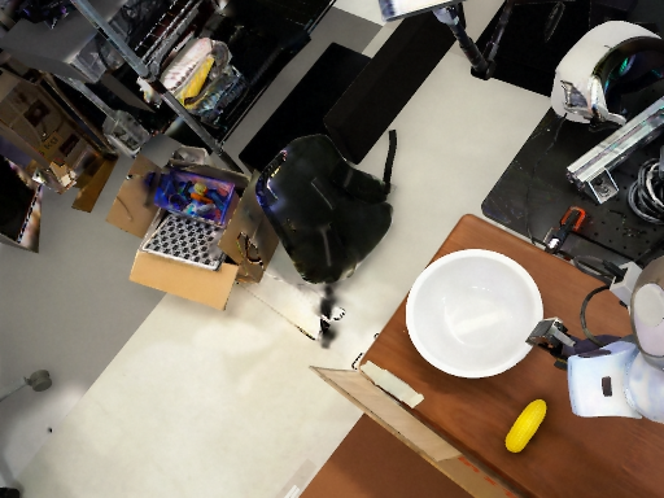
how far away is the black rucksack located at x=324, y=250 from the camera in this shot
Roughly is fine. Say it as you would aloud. One hundred eighty-five centimetres.
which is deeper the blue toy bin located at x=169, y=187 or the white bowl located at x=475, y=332 The blue toy bin.
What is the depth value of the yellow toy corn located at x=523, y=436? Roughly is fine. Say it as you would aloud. Ninety centimetres.
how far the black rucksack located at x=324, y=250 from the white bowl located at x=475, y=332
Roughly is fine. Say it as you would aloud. Eighty-nine centimetres.
